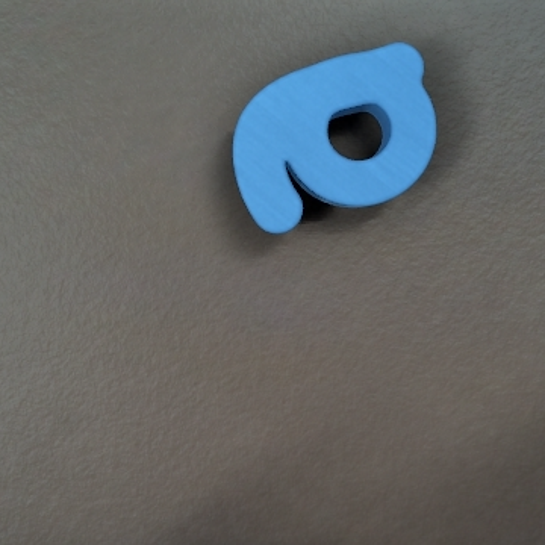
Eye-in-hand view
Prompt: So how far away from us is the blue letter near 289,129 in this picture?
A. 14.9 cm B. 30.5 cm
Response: A

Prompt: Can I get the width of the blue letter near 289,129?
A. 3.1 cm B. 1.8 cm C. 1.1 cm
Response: A

